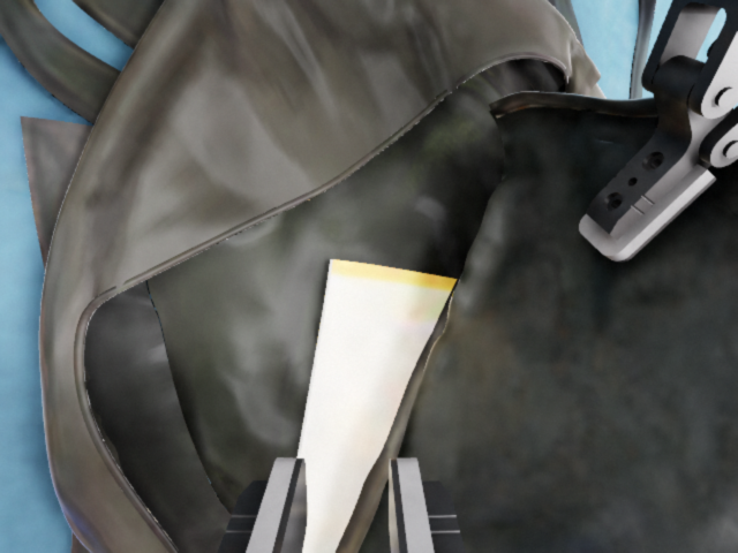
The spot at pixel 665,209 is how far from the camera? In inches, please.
I'd estimate 5.6 in.
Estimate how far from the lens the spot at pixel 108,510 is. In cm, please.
The spot at pixel 108,510 sits about 16.7 cm away.
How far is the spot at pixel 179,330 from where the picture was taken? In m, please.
That's 0.188 m.
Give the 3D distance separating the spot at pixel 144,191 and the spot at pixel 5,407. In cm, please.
Around 9.3 cm, point to point.
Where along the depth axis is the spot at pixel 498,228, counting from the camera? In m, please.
Approximately 0.209 m.
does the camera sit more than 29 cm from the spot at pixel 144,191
No
